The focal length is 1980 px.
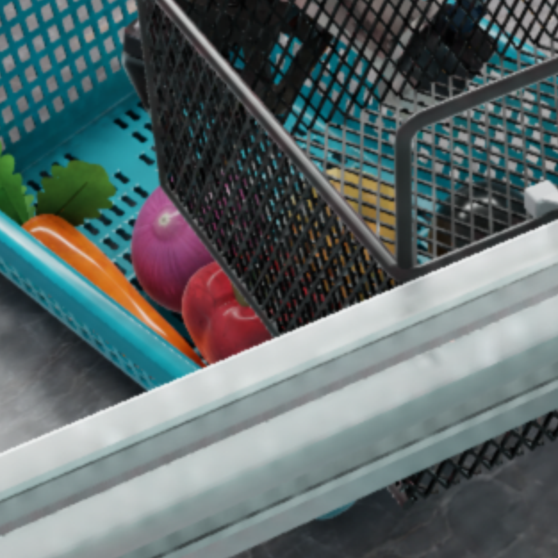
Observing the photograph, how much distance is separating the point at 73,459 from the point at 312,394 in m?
0.057

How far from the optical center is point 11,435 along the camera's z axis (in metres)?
0.955

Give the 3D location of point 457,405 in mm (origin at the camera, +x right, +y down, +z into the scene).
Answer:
(40, 28, 441)

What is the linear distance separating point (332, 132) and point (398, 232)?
0.629m

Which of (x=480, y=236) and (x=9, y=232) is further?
(x=480, y=236)

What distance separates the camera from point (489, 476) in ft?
3.066

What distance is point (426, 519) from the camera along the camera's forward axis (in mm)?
920

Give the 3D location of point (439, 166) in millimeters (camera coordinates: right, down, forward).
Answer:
(86, -60, 1063)

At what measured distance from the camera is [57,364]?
983 millimetres

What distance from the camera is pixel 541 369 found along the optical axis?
0.462 metres

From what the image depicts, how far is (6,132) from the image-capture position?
1049 mm

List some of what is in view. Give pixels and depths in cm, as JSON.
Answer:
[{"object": "black wire mesh basket", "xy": [402, 268], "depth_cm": 45.5}]

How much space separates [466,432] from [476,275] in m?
0.036

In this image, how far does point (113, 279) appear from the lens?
38.13 inches

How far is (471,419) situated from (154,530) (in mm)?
81

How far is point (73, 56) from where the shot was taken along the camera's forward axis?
1063mm
